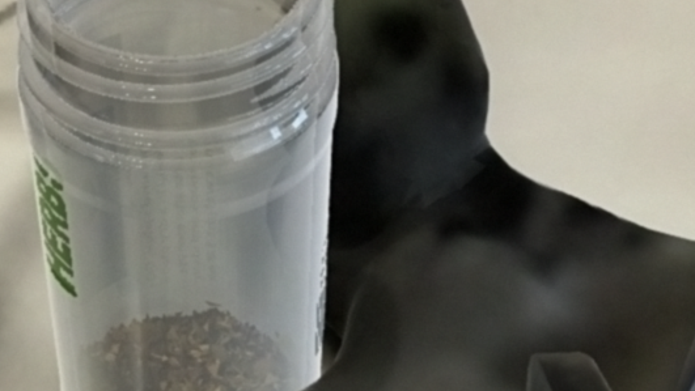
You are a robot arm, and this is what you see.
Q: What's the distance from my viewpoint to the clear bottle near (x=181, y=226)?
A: 23.1 cm.
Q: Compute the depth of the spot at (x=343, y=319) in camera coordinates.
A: 29.0 cm.
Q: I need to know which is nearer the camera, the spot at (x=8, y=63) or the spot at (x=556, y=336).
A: The spot at (x=556, y=336).
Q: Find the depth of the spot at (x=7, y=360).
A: 30.6 cm.
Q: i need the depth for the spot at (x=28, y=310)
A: 31.6 cm.
